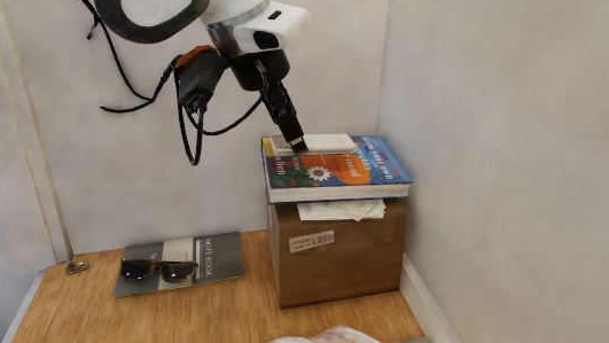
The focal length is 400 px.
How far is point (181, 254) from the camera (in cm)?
76.8
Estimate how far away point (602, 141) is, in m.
0.34
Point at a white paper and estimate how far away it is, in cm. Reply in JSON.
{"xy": [307, 213], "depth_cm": 61.5}
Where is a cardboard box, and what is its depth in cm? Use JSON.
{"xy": [362, 246], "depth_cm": 64.6}
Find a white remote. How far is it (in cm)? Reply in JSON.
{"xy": [329, 143], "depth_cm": 63.8}
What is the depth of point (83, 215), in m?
0.73
